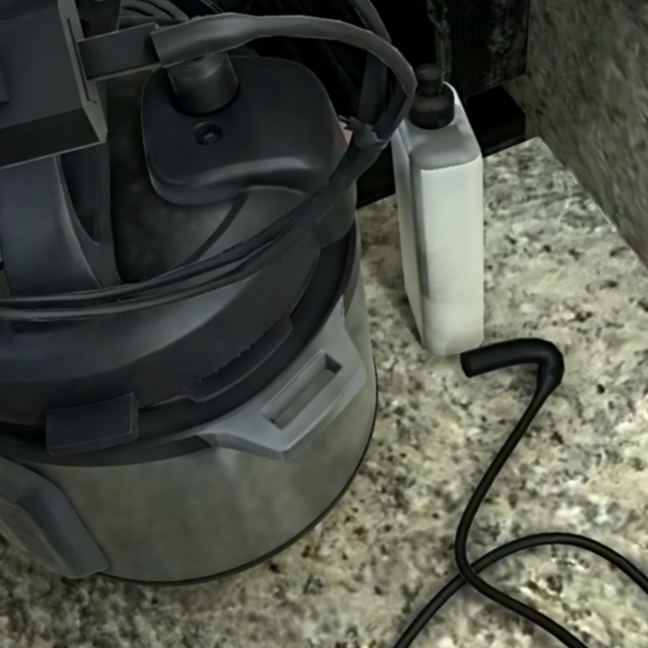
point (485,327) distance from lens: 73 centimeters.
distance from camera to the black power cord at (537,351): 68 centimeters.
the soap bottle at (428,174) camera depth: 58 centimeters.
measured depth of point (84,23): 40 centimeters.
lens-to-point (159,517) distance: 54 centimeters.
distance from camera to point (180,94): 48 centimeters.
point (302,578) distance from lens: 64 centimeters.
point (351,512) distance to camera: 67 centimeters.
